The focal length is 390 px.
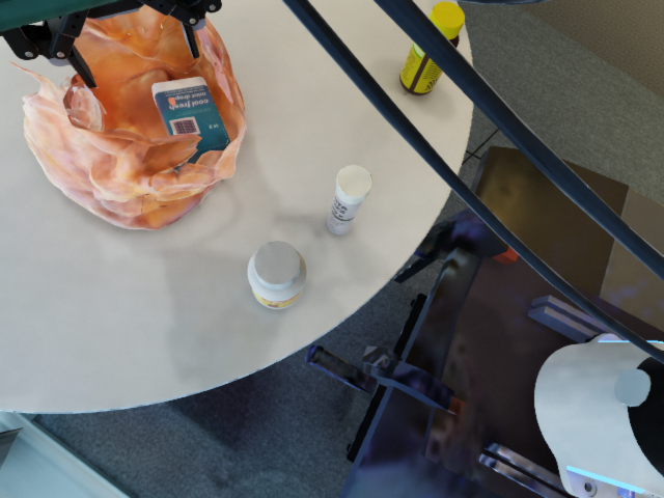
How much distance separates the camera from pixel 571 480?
1.326 ft

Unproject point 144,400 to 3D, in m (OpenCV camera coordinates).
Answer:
(-0.181, 0.147, 0.373)

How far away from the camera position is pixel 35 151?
38.6 centimetres

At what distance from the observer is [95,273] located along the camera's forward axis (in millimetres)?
401

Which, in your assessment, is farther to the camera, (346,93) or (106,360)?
(346,93)

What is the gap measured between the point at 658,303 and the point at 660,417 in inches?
13.05

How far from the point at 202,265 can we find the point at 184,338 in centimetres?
7.9

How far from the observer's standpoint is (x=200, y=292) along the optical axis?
40.9cm

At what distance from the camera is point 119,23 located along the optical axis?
1.253 ft

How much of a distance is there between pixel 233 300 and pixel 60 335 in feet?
0.551

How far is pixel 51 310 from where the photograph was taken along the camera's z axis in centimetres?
38.5

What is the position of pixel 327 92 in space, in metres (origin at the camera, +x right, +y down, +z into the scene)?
(-0.006, -0.203, 0.502)

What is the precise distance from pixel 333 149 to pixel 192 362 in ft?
0.954

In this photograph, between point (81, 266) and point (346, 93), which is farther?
point (346, 93)

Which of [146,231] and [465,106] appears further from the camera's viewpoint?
[465,106]

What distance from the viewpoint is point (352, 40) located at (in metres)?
0.532

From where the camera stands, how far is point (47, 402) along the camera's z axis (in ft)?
1.188
